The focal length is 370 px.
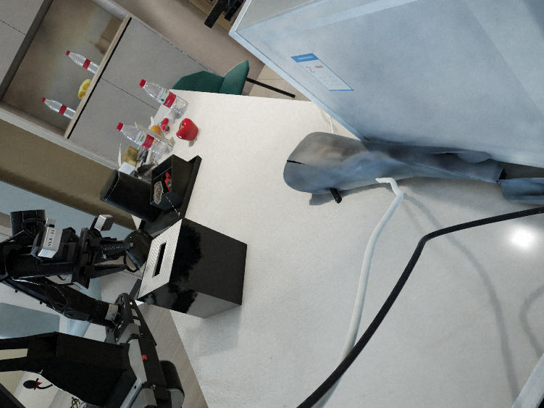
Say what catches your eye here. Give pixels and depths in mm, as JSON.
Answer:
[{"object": "green chair", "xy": [236, 87], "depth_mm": 2444}, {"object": "white power cable", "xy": [390, 214], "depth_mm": 351}]

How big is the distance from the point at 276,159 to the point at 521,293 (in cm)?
55.5

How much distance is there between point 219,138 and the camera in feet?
3.767

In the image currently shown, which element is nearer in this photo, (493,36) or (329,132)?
(493,36)

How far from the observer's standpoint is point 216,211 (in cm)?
95.9

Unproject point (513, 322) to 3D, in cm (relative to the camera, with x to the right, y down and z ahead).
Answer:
(22.9, 11.2, 35.4)

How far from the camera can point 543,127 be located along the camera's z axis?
0.967ft

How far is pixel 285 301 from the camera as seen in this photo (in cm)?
61.6

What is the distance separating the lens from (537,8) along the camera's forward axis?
0.655ft

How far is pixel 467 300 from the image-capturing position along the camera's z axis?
15.54 inches

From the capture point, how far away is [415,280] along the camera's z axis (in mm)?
450

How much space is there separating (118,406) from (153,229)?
1.742ft

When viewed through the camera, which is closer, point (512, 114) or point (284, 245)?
point (512, 114)

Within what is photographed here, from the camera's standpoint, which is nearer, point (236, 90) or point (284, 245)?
point (284, 245)

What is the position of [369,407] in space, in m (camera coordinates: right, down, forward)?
(0.112, 0.234, 0.431)

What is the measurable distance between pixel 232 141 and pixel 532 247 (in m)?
0.814

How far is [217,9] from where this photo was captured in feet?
5.942

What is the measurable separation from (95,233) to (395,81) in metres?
0.960
